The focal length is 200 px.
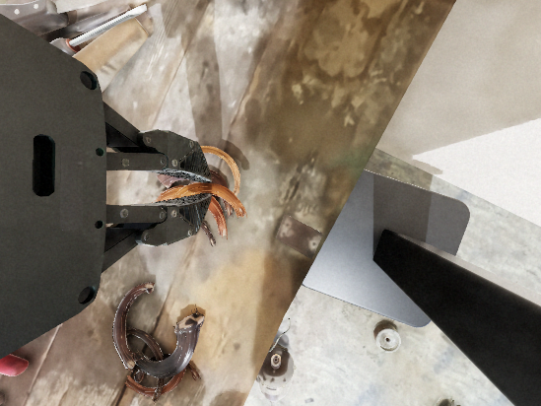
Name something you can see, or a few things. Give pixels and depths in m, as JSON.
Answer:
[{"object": "hammer", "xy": [114, 48], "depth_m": 0.232}, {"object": "black handled knife", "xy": [42, 20], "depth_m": 0.245}]

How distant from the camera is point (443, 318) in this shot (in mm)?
429

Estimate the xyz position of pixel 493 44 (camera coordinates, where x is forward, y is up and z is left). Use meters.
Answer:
(0.321, 0.297, -0.420)

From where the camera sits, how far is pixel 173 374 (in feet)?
0.859

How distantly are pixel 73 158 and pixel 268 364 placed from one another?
1.358m

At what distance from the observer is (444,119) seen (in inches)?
22.78

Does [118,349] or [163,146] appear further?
[118,349]

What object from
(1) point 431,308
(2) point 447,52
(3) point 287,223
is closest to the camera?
(3) point 287,223

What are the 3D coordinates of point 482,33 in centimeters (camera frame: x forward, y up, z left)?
(31.3, 31.1, -38.9)

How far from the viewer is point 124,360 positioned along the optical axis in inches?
10.51

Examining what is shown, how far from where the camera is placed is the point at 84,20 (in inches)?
10.14

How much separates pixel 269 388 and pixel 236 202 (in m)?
1.229

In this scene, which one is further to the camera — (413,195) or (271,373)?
(271,373)

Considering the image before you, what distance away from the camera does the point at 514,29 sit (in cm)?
28.3

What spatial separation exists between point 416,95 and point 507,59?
0.709ft

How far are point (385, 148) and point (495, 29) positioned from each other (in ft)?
2.545

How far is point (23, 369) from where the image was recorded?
306 mm

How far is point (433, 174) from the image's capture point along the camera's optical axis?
105.4 centimetres
